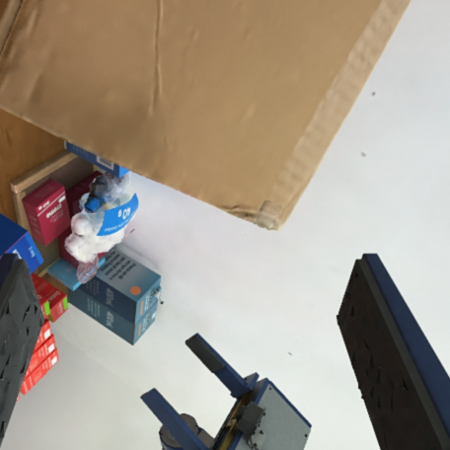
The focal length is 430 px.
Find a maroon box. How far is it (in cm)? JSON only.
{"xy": [54, 216], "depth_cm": 61.4}
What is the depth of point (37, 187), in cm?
59.0
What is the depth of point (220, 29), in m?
0.153
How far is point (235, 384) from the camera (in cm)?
51.9
